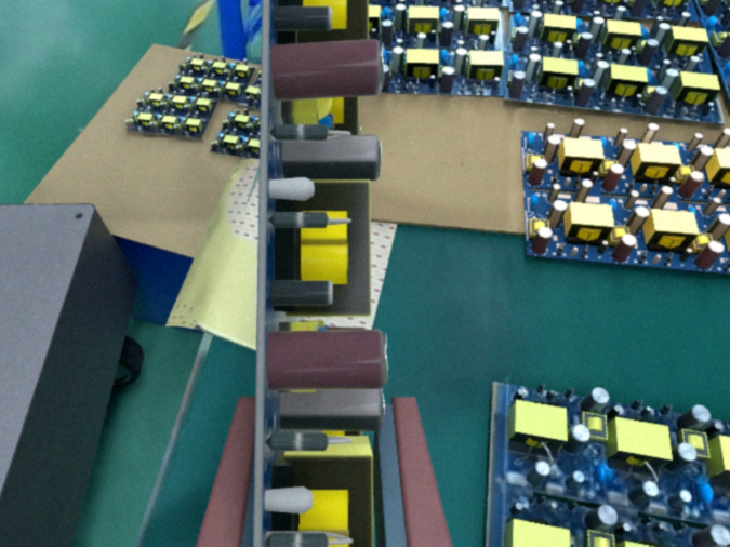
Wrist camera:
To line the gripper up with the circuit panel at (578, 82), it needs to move 15.9 centimeters to the right.
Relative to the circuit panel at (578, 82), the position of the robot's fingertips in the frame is lower.
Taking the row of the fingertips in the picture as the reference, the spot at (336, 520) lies below it.
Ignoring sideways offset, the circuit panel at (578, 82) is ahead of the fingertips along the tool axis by 31.1 centimeters.
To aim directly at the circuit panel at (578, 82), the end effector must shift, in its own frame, down.
